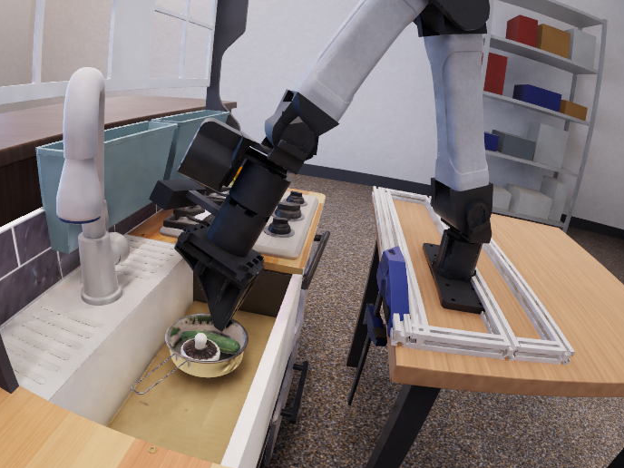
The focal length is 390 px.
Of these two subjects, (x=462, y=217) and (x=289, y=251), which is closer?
(x=462, y=217)

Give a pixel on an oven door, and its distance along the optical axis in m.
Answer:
(292, 413), 0.756 m

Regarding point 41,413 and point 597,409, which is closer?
point 41,413

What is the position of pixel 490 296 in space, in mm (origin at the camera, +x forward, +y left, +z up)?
(482, -241, -83)

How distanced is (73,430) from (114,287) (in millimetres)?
190

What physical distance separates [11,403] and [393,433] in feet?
1.336

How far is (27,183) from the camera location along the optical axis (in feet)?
1.513

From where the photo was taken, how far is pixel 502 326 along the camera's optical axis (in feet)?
1.389

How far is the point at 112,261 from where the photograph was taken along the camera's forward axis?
37.8 centimetres

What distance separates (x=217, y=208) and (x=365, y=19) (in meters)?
0.274

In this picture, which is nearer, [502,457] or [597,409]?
[502,457]

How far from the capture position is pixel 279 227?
589 mm

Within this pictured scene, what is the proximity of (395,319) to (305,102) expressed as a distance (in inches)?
9.70

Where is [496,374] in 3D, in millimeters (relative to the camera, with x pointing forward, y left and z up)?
(362, -198, -147)

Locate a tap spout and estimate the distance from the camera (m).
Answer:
(73, 207), 0.228 m

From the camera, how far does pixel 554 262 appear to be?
69.1cm

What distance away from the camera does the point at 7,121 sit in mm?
622

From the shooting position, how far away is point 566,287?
58.8 centimetres

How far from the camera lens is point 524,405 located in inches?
39.80
